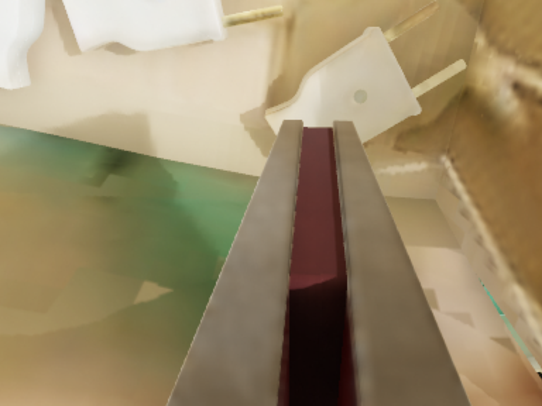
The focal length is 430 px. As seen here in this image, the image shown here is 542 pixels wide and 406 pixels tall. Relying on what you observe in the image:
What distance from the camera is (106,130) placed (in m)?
0.150

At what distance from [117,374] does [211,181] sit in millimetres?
76

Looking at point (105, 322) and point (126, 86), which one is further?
point (126, 86)

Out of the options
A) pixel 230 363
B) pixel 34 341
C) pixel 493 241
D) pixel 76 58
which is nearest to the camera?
pixel 230 363

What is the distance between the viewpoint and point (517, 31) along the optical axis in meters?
0.113

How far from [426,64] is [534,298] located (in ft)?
0.255

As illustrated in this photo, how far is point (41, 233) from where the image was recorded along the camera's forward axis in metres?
0.115

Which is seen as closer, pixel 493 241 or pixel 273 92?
pixel 493 241

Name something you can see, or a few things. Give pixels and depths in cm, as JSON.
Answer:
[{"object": "white plug", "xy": [335, 90], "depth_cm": 12.7}]

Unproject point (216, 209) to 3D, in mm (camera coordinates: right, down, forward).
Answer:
(-17, 2, 138)

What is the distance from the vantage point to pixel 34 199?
12.5 centimetres

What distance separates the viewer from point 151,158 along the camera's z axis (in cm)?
15.2

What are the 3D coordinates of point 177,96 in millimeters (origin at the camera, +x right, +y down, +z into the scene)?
(-31, -35, 145)

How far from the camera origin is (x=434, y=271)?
0.129m

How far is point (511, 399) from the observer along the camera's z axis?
9.7 cm

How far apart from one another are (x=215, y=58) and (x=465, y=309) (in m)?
0.107

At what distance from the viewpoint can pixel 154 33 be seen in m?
0.124
